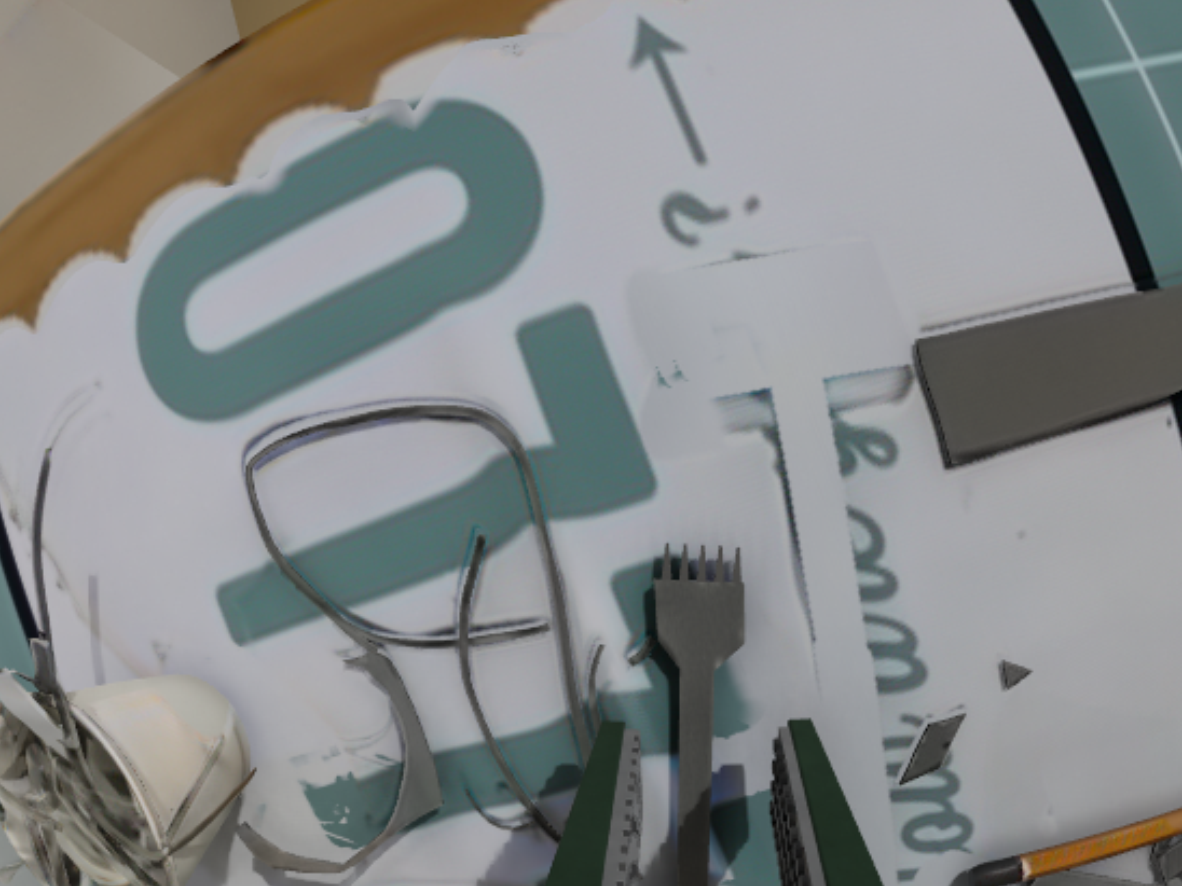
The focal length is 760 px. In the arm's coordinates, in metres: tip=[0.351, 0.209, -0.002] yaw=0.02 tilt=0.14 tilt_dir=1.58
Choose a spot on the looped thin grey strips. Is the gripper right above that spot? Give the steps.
Looped thin grey strips: pixel (376, 414)
Spot straight below the gripper: (704, 743)
Error right in the image ≈ -0.073 m
Error up in the image ≈ 0.072 m
Image right, in the arm's axes = (cos(yaw), sin(yaw)) = (cos(0.02), sin(0.02)) = (1.000, 0.020)
Image up, in the arm's axes = (-sin(yaw), cos(yaw)) = (-0.020, 1.000)
Move = error right × image right + error up × image up = -0.073 × (1.000, 0.020) + 0.072 × (-0.020, 1.000) = (-0.074, 0.071) m
New position = tip + move = (0.351, 0.209) + (-0.074, 0.071) = (0.277, 0.280) m
Length of the move = √((-0.074)² + 0.071²) = 0.103 m
Lined up (within 0.02 m)? 0.103 ≥ 0.02, so no
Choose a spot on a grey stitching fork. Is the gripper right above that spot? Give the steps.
Grey stitching fork: pixel (699, 611)
Spot straight below the gripper: (704, 743)
Error right in the image ≈ -0.001 m
Error up in the image ≈ 0.031 m
Image right, in the arm's axes = (cos(yaw), sin(yaw)) = (cos(0.02), sin(0.02)) = (1.000, 0.020)
Image up, in the arm's axes = (-sin(yaw), cos(yaw)) = (-0.020, 1.000)
Move = error right × image right + error up × image up = -0.001 × (1.000, 0.020) + 0.031 × (-0.020, 1.000) = (-0.002, 0.031) m
New position = tip + move = (0.351, 0.209) + (-0.002, 0.031) = (0.349, 0.240) m
Length of the move = √((-0.002)² + 0.031²) = 0.031 m
Lined up (within 0.02 m)? 0.031 ≥ 0.02, so no
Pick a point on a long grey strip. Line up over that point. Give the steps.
Long grey strip: pixel (1021, 365)
Spot straight below the gripper: (704, 743)
Error right in the image ≈ 0.071 m
Error up in the image ≈ 0.084 m
Image right, in the arm's axes = (cos(yaw), sin(yaw)) = (cos(0.02), sin(0.02)) = (1.000, 0.020)
Image up, in the arm's axes = (-sin(yaw), cos(yaw)) = (-0.020, 1.000)
Move = error right × image right + error up × image up = 0.071 × (1.000, 0.020) + 0.084 × (-0.020, 1.000) = (0.069, 0.085) m
New position = tip + move = (0.351, 0.209) + (0.069, 0.085) = (0.420, 0.294) m
Length of the move = √(0.069² + 0.085²) = 0.109 m
Lined up before the move (within 0.02 m)? 0.109 ≥ 0.02, so no
